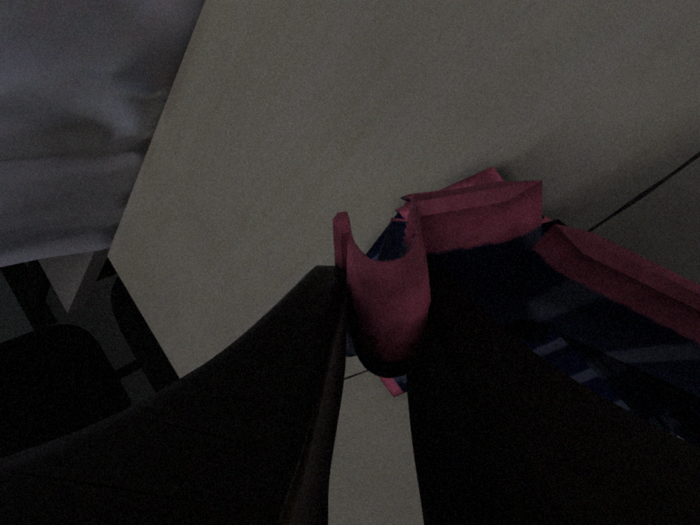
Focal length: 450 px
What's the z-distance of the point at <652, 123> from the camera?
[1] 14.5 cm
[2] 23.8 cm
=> [2] 23.8 cm
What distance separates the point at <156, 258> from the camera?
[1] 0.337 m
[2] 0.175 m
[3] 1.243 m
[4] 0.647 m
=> [4] 0.647 m
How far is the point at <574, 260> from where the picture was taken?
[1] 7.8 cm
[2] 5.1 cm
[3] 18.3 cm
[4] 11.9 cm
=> [1] 7.8 cm
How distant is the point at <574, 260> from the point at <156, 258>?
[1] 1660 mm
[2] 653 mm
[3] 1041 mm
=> [2] 653 mm
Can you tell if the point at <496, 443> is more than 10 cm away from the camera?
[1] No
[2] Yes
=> [1] No
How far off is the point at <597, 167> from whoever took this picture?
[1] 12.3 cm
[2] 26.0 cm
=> [2] 26.0 cm
